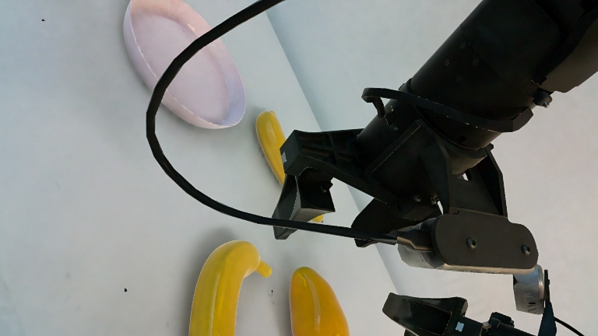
**Question:** Quick one: depth of the spot at pixel (498, 49)?
**Answer:** 0.200 m

**Question:** Depth to the spot at pixel (505, 328), please.
**Answer:** 0.397 m

**Question:** I need the depth offset of the spot at pixel (218, 108) relative to the yellow banana near (207, 299), please.
**Answer:** 0.193 m

**Question:** What is the direct line distance between the spot at pixel (505, 328) and the yellow banana near (207, 299)?
**Answer:** 0.269 m

**Question:** Report the depth value at the spot at pixel (253, 50).
**Answer:** 0.732 m

**Question:** i need the depth for the spot at pixel (230, 90)
**Answer:** 0.592 m

**Question:** How far is the spot at pixel (313, 208) from me, looking through this camera?
**Answer:** 0.257 m

**Question:** The spot at pixel (218, 108) is how far from the spot at pixel (253, 50)?
**Answer:** 0.217 m

